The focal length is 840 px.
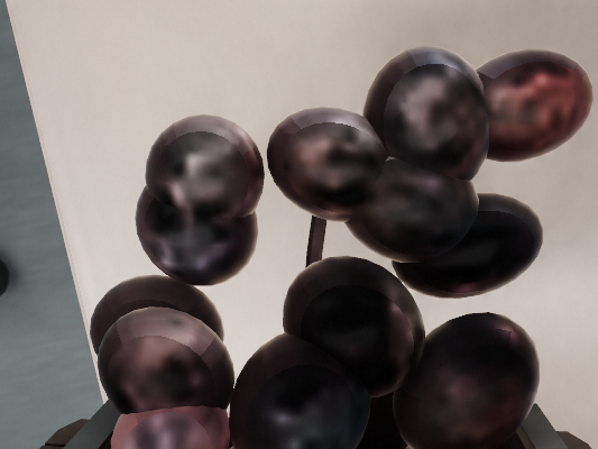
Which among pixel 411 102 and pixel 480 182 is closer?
pixel 411 102

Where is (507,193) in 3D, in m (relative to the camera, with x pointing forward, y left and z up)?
(0.227, -0.057, 0.008)

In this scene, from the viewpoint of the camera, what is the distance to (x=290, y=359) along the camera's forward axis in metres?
0.118

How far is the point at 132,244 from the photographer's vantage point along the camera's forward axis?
0.232 metres

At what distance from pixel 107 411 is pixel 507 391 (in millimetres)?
64

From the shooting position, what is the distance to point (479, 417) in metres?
0.120

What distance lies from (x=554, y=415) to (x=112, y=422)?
0.147m

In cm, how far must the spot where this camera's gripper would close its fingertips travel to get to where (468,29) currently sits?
12.3

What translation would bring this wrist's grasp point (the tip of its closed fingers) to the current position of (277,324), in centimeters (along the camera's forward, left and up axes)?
(8.5, 1.0, 1.2)

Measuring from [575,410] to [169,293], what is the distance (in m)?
0.147

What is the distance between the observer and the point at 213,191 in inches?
4.97

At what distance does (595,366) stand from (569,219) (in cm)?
4.3

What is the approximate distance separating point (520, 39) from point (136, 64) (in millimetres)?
102

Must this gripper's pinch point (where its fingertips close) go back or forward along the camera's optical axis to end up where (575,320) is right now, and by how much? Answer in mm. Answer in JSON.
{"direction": "forward", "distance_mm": 82}

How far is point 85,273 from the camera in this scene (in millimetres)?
234

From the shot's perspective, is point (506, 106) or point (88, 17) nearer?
point (506, 106)

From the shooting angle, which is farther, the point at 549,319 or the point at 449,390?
the point at 549,319

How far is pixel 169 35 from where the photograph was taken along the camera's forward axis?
0.223 m

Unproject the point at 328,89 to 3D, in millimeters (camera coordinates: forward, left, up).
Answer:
(224, -8, 36)

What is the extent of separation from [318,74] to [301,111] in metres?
0.094

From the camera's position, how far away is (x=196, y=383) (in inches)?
4.74

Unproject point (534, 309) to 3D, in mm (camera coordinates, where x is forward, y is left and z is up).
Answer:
(232, -65, -24)

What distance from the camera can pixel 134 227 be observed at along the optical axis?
23.2 cm

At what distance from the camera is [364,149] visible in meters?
0.128

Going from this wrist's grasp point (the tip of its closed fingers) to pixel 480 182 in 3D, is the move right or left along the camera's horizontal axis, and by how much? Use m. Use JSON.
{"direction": "right", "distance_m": 0.045}
